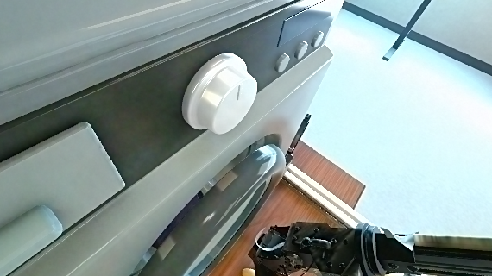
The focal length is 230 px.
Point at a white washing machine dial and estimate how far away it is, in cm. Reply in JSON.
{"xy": [233, 92], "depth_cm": 12.1}
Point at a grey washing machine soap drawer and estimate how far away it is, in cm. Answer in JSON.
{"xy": [59, 174], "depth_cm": 8.4}
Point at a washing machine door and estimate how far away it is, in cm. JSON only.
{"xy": [222, 217], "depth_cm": 18.7}
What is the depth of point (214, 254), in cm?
34.6
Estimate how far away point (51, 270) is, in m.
0.109
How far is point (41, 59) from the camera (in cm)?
6.4
